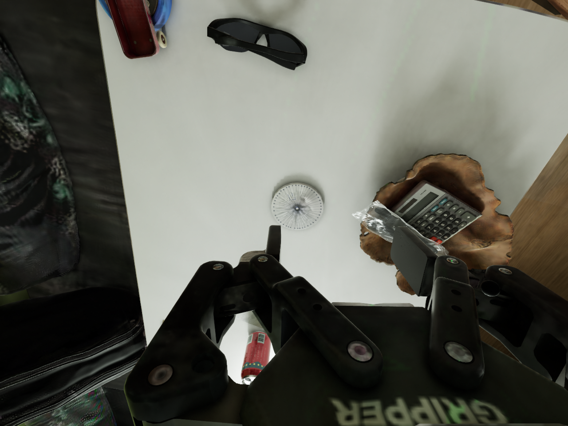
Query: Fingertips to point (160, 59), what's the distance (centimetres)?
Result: about 42.4 cm
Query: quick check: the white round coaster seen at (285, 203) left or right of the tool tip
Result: left
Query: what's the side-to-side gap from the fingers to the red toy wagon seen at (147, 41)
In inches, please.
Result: left 9.1 in
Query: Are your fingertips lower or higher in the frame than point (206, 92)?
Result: lower
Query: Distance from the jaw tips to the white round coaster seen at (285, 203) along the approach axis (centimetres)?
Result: about 34.3 cm
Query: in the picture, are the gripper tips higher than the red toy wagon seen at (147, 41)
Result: no
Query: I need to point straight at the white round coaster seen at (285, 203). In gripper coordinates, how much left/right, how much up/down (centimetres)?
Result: left 3.2 cm and down 10.5 cm
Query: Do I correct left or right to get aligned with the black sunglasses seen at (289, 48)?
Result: left
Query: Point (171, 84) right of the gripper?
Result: no
